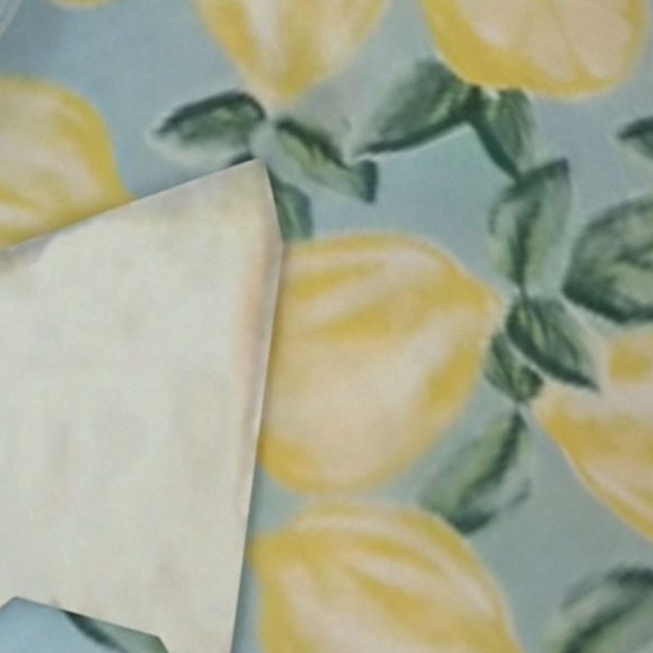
How far off is pixel (299,385) from whoever took this picture? About 53.0 cm
How far away from the viewer does the paper towel at (20,383) sit? About 51.2 cm
From the camera, how far is pixel (325,393)? About 53.0 cm
Estimate the distance between the camera and pixel (530,650). About 52.3 cm
Could you estimate how far pixel (112,397) is from the camera? About 51.6 cm
